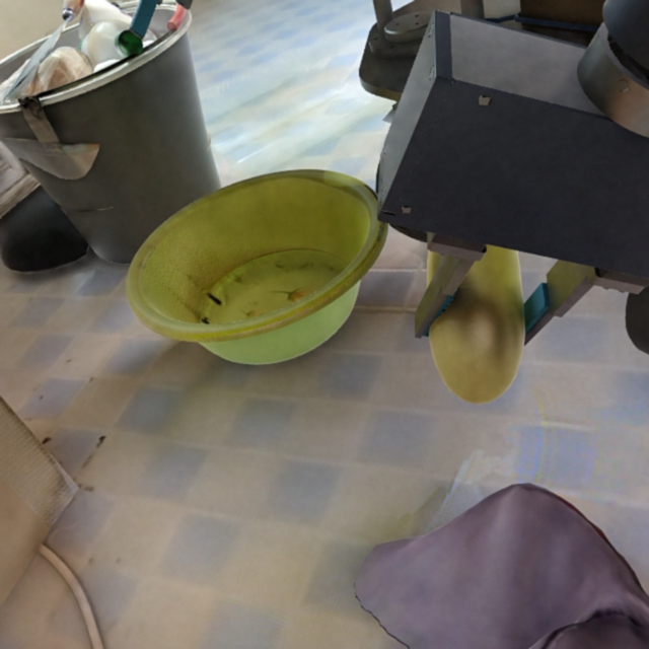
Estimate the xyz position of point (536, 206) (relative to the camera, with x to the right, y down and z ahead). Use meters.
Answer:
(0.086, -0.048, 0.272)

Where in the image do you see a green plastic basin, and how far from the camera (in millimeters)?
(200, 280), 878 millimeters

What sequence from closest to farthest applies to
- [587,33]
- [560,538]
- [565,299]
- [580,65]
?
[580,65]
[565,299]
[560,538]
[587,33]

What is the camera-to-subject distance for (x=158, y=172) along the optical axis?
0.93m

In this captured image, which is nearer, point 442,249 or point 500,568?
point 442,249

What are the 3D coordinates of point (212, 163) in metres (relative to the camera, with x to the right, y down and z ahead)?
(-0.172, -0.246, 1.035)

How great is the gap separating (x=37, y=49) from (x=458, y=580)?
3.245ft

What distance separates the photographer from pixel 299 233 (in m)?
0.90

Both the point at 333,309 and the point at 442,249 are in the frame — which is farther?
the point at 333,309

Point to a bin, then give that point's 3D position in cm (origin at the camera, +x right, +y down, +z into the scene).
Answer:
(161, 147), at (-22.1, -24.0, 91.5)

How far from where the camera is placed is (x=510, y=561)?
1.579 feet

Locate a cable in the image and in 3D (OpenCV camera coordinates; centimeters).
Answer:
(88, 615), at (-20.7, 25.5, 59.2)

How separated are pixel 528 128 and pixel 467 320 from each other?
128 millimetres

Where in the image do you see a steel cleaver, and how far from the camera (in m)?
(73, 10), 0.988 m

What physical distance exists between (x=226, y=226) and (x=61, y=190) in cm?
24.9

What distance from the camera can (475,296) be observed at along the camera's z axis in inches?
13.97

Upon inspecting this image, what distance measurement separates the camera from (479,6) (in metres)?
0.65

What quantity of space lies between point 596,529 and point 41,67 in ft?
2.71

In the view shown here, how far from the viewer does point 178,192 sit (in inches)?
38.16

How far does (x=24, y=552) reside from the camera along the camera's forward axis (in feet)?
2.13

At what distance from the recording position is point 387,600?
0.49 m
